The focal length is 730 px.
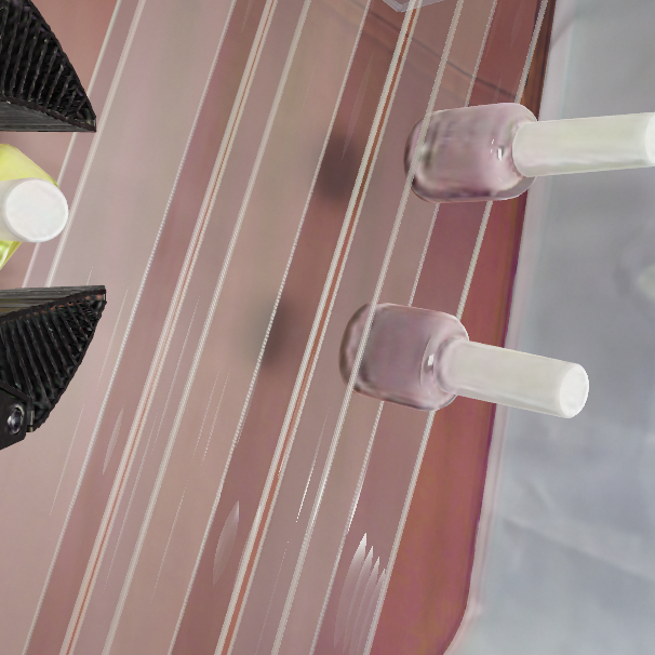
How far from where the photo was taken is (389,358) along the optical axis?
23.5 cm

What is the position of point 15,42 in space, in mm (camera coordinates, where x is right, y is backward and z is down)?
(-63, -149, -58)

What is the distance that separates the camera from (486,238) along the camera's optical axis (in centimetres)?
38.6

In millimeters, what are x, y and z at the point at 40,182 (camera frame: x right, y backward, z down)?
(-70, -178, -35)

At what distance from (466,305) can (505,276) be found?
0.113 feet

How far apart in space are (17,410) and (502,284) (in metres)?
0.30

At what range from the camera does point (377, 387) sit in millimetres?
242

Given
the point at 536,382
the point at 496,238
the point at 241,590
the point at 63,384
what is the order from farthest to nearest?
1. the point at 496,238
2. the point at 241,590
3. the point at 536,382
4. the point at 63,384

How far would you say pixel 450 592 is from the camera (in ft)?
1.32

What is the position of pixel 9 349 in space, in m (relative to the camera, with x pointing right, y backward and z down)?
(-0.063, -0.145, 0.004)

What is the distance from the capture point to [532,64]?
39.3 centimetres

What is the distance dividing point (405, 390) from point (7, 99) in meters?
0.14

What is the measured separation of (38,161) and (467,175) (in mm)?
142

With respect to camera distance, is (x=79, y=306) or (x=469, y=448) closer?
(x=79, y=306)

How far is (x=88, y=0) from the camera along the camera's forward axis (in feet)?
0.80

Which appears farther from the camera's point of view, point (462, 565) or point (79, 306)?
point (462, 565)

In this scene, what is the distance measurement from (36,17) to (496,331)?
0.30 metres

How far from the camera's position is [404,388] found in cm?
23.1

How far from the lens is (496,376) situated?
0.21 meters

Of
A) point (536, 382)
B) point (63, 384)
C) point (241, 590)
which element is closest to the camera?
point (63, 384)

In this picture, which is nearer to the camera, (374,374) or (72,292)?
(72,292)

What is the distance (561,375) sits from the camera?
192mm

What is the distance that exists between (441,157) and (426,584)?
24.0cm
